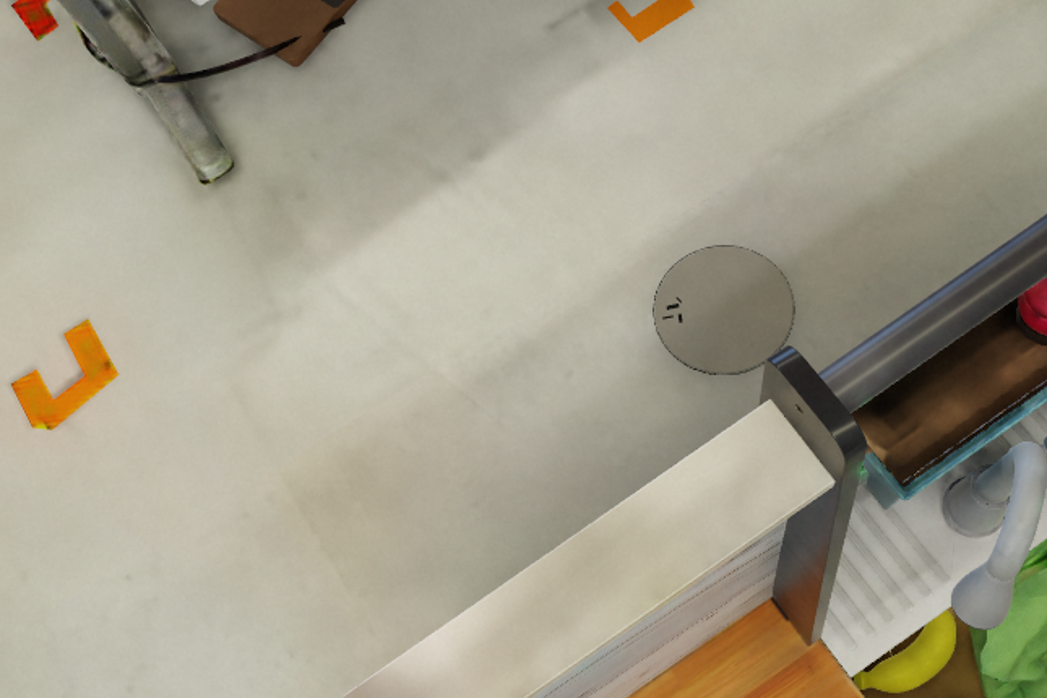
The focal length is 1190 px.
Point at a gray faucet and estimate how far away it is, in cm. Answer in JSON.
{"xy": [976, 599], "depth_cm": 79.1}
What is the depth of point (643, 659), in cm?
85.5
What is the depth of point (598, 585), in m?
0.524
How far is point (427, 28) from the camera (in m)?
1.900
